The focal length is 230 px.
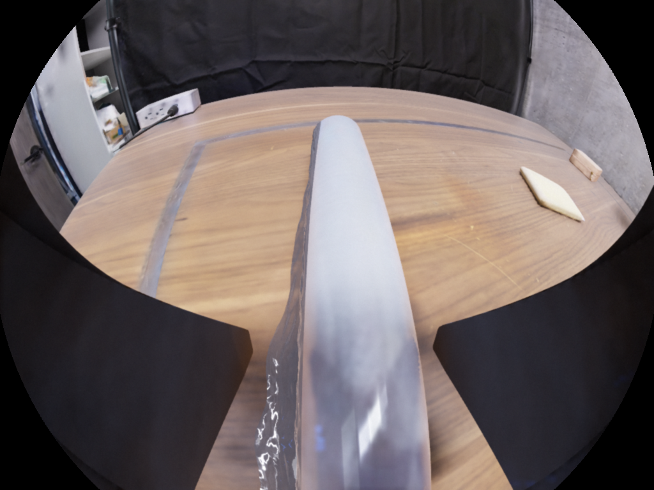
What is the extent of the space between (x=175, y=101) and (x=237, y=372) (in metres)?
0.520

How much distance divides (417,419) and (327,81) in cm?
69.6

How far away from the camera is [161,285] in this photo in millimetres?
123

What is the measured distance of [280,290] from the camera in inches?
4.95

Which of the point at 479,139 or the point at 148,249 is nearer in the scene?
the point at 148,249

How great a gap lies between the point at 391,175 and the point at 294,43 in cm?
52.5

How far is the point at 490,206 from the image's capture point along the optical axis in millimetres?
182

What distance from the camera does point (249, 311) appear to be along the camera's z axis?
0.117m

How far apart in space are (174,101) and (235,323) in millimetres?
487

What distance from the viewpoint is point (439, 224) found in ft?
0.533

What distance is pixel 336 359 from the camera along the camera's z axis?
2.47 inches

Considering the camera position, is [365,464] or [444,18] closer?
[365,464]

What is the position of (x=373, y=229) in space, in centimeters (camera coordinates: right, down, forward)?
(2.0, -0.7, 9.6)

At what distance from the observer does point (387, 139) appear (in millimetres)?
258

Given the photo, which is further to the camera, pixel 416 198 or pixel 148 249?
pixel 416 198

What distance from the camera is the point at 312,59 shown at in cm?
46.9

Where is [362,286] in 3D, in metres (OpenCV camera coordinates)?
(0.012, 0.014, 0.077)
